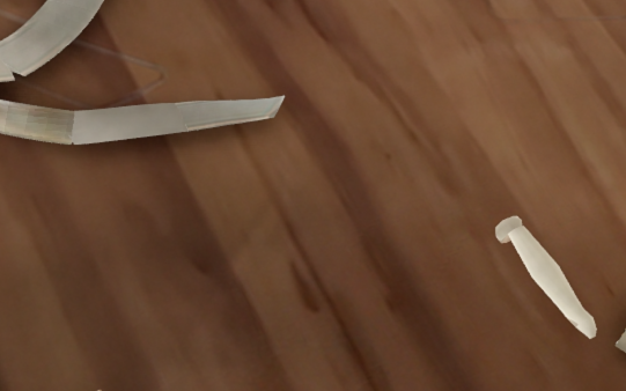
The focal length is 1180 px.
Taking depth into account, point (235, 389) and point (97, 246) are 6.8 cm apart.
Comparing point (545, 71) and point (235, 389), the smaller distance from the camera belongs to point (235, 389).
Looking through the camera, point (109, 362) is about 37.4 cm away.
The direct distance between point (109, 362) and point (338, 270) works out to 8.3 cm.
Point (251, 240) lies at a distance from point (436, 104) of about 9.6 cm.
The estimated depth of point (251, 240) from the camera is 40.6 cm.
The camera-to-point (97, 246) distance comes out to 39.7 cm.
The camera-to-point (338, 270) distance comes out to 40.4 cm.
